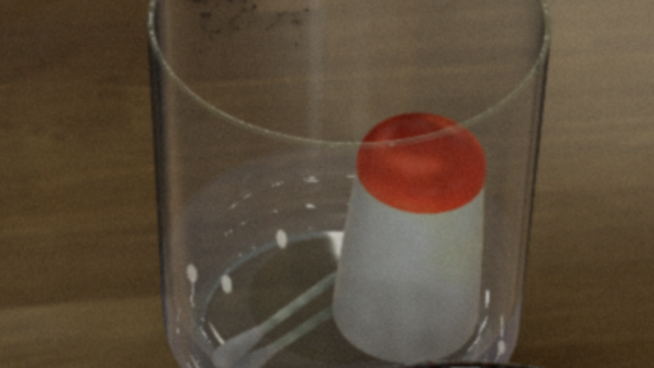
**Depth of pixel (x=68, y=302) from the viewer?
a) 52.3 centimeters
b) 75.9 centimeters**
b

**Depth reading at pixel (x=147, y=193)?
a) 79.0 centimeters
b) 141.5 centimeters**
a

**how far is pixel (x=127, y=209) from pixel (x=603, y=262) in real life
a) 22.7 centimeters
b) 6.2 centimeters
c) 11.8 centimeters**
c

**40 centimeters — is pixel (x=111, y=311) closer than that to the camera?
a) Yes
b) No**
b

**What is the Euclidean distance between pixel (x=14, y=341) and pixel (x=147, y=193)?
a) 17.7 centimeters
b) 10.4 centimeters
c) 6.2 centimeters**
c

**please estimate depth for pixel (x=127, y=209)
a) 45.7 centimeters
b) 78.5 centimeters**
b

